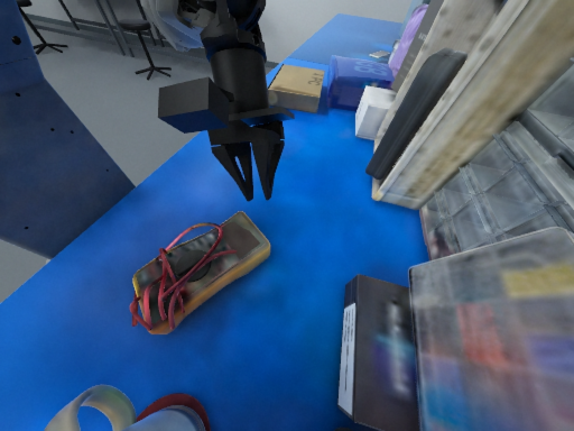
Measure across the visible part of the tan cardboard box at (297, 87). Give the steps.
Physical size ≈ 16.5 cm
Endpoints: (270, 83), (320, 92)
Size in pixels = sqrt((320 - 270)^2 + (92 - 83)^2) = 51 px
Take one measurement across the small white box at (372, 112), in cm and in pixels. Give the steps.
Physical size ≈ 15.0 cm
Endpoints: (363, 138), (381, 88)
Size in pixels = sqrt((381 - 363)^2 + (138 - 88)^2) = 53 px
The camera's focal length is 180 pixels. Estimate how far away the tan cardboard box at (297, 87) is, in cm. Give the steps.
Depth = focal length * physical size / size in pixels = 180 * 16.5 / 51 = 58.2 cm
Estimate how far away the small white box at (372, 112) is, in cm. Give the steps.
Depth = focal length * physical size / size in pixels = 180 * 15.0 / 53 = 50.9 cm
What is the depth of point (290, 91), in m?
0.57
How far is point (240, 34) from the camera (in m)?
0.17
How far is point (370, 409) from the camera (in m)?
0.17
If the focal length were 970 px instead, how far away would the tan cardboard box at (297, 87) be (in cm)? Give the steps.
Depth = focal length * physical size / size in pixels = 970 * 16.5 / 51 = 313.8 cm
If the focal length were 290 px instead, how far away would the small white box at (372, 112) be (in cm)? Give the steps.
Depth = focal length * physical size / size in pixels = 290 * 15.0 / 53 = 82.1 cm
